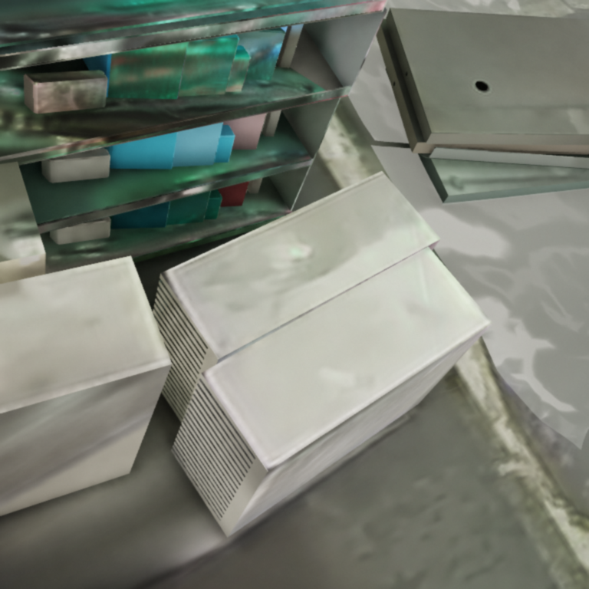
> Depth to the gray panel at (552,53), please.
27.6in
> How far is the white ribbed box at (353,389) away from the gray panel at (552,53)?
17.9in
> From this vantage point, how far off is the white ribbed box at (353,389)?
15.7in
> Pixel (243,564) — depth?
17.9in
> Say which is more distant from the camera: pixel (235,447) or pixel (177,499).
pixel (177,499)
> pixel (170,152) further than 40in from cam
no
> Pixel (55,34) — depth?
13.0in
